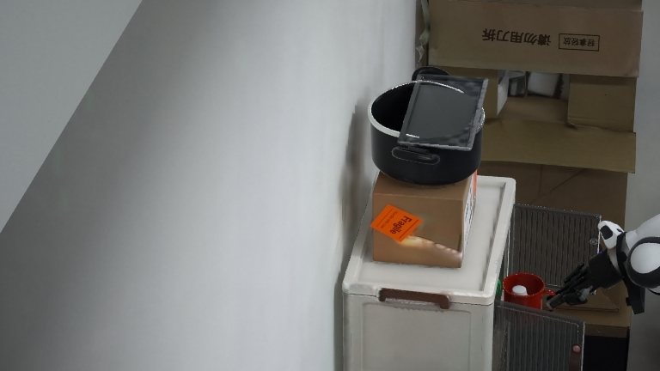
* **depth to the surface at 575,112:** 5.23m.
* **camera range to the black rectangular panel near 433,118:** 4.20m.
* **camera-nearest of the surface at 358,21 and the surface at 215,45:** The surface at 215,45.
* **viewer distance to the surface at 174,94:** 2.77m.
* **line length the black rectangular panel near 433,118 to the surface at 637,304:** 0.59m.
